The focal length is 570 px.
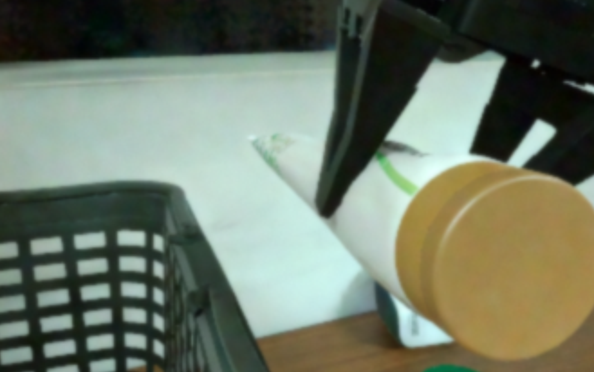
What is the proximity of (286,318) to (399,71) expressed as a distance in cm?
69.3

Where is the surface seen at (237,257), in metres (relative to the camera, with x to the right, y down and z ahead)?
(-0.081, 0.095, 0.761)

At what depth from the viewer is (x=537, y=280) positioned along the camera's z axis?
13.8 centimetres

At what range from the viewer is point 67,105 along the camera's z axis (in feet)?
2.085

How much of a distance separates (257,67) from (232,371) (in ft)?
1.940

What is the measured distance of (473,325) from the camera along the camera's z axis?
13.6cm

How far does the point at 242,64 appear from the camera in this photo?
0.743 meters

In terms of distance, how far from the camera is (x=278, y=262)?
790 millimetres

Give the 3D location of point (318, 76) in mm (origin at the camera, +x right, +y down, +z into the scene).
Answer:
(27, -146, 761)

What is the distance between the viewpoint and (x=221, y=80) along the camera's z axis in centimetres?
70.5

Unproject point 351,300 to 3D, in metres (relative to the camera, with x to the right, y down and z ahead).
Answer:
(0.079, 0.170, 0.855)

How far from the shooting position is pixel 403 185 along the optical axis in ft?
0.515

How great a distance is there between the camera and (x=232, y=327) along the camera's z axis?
221 mm

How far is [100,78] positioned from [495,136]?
561 millimetres

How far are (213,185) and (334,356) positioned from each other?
0.272m

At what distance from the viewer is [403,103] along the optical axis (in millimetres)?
164
